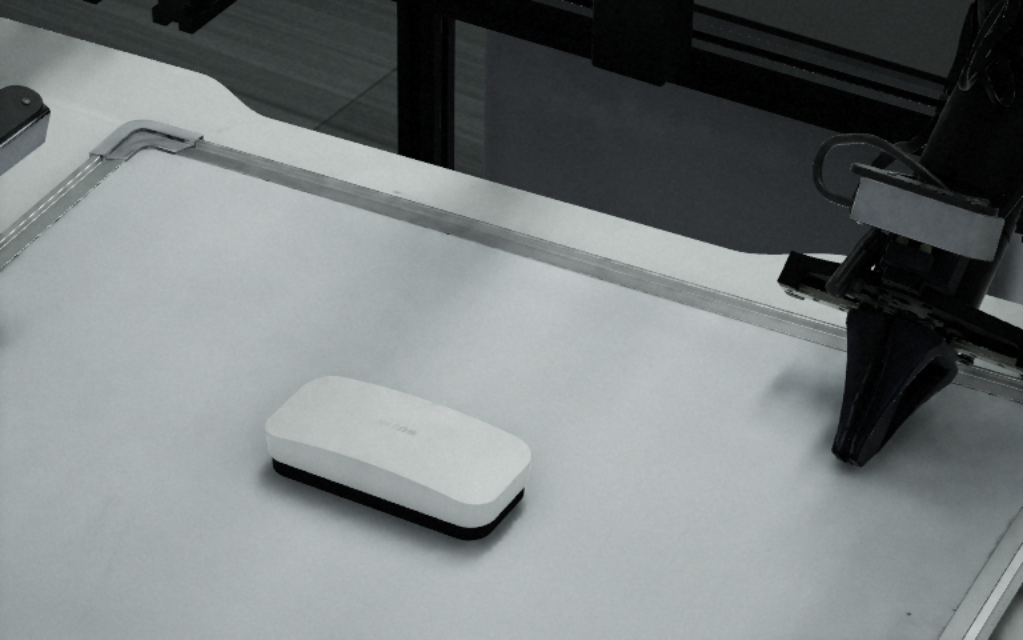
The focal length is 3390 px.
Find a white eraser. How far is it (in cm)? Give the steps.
Location: (458, 490)
Endpoints: (277, 410), (521, 498)
Span in pixels = √((521 − 277)² + (498 − 410)²) = 259 px
Physical span ≈ 13.1 cm
Distance = focal length × physical span / span in pixels = 3390 × 13.1 / 259 = 171.5 cm
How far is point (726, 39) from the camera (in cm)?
208.2
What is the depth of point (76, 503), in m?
1.650
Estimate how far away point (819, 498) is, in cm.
166.3
